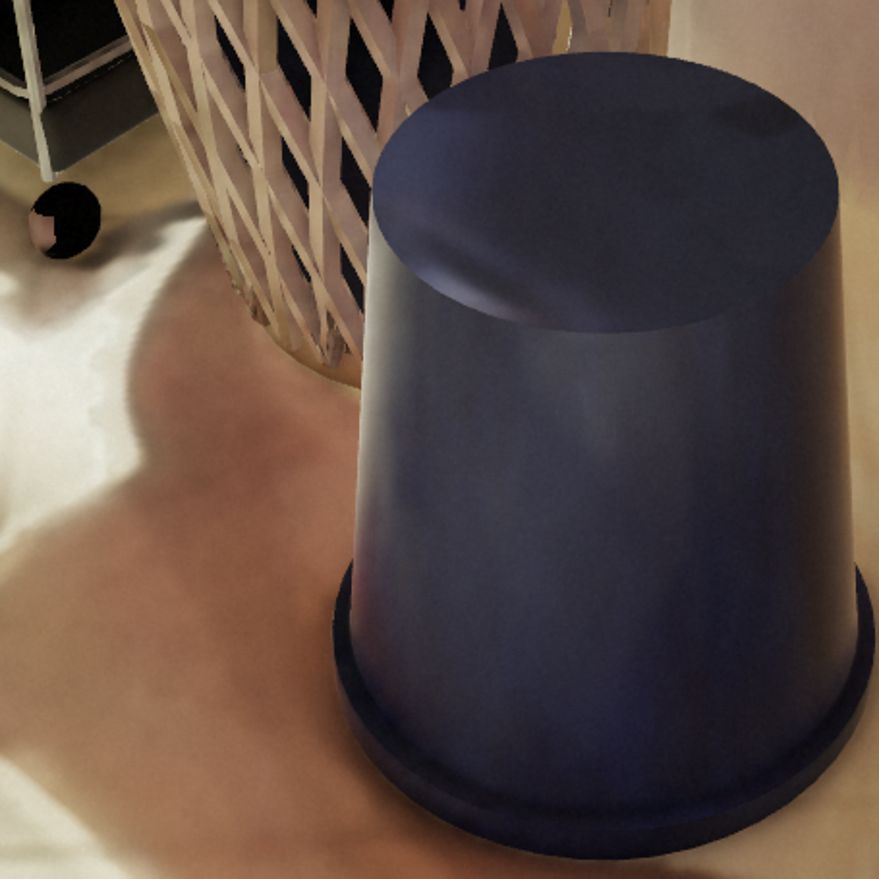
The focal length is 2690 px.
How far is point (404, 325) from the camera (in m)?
1.17
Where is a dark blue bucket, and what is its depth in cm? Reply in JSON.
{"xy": [576, 259], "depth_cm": 115.5}
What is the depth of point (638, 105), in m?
1.24
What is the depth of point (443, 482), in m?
1.20
